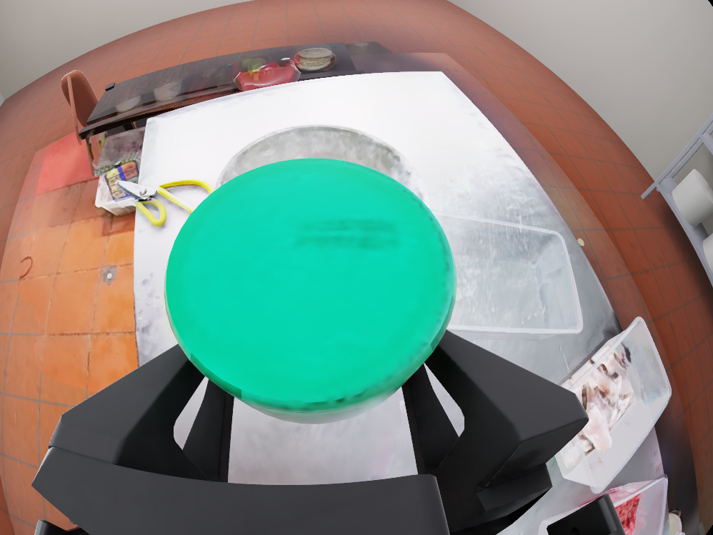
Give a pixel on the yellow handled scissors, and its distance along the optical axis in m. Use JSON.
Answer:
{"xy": [141, 191], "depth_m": 0.357}

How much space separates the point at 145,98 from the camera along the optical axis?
1.00m

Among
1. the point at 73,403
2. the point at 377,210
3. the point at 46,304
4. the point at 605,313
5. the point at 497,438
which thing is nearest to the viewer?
the point at 497,438

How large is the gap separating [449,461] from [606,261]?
6.196 feet

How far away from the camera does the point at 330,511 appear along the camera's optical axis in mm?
35

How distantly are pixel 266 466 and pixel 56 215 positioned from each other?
185.2cm

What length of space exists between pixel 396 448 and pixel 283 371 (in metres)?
0.27

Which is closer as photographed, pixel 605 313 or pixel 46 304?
pixel 605 313

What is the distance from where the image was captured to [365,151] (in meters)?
0.31

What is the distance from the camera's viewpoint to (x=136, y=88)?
1.05 metres

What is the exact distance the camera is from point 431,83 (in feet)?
1.82

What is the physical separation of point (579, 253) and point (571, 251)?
0.050 feet

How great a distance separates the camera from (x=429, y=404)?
98 mm

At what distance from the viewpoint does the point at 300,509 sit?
0.04m

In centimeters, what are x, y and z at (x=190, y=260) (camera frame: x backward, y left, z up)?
(-5.8, 3.3, 0.1)

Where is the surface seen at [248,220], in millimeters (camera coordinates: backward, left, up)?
(-65, 23, 10)

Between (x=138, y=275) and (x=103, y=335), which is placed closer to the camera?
(x=138, y=275)

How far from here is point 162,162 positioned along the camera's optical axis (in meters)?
0.40
